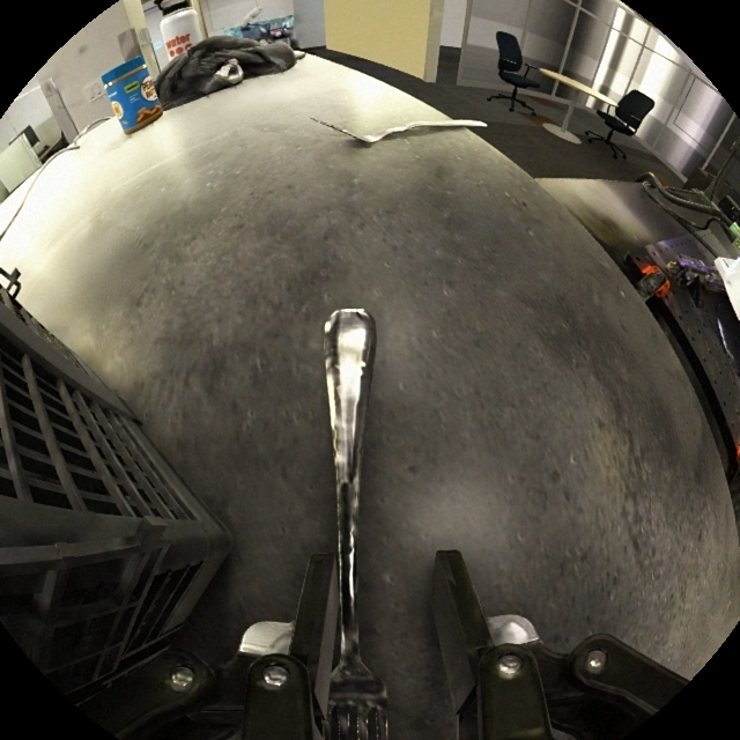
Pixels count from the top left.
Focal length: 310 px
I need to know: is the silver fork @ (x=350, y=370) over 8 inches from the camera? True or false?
False.
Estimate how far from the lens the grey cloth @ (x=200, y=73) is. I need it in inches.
11.1 inches.
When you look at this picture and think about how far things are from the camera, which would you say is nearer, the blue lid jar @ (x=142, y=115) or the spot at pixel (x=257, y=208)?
The spot at pixel (x=257, y=208).
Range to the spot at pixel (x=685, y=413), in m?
0.104 meters.
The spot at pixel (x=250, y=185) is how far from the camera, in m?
0.168 meters.
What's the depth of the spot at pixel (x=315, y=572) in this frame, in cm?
6.9 centimeters.
